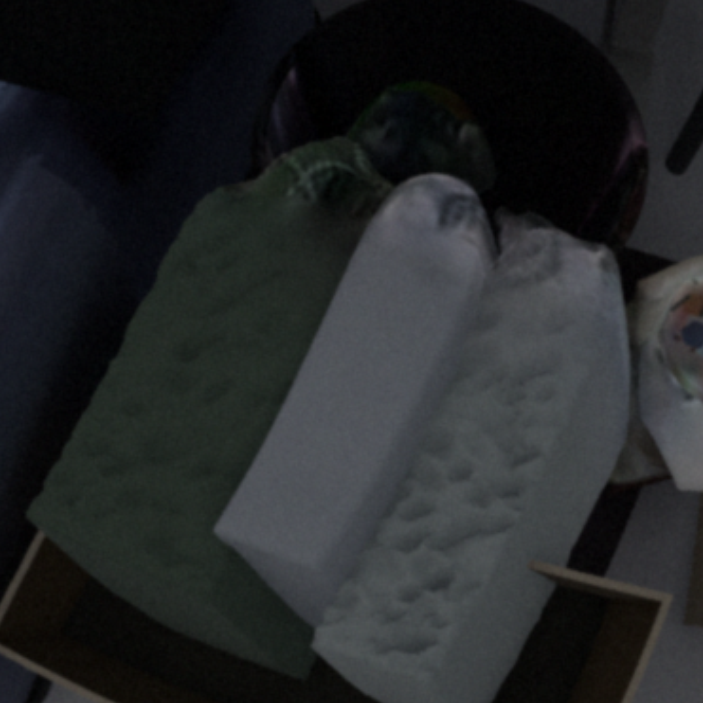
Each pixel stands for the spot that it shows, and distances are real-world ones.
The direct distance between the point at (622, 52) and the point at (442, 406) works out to 25.5 in.
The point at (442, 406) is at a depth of 14.1 in.
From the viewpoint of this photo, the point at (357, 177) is 15.0 in away.
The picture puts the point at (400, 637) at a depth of 13.1 in.
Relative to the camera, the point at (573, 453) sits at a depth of 15.1 in.
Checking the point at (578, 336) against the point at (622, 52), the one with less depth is the point at (578, 336).
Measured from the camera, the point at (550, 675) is 17.8 in away.
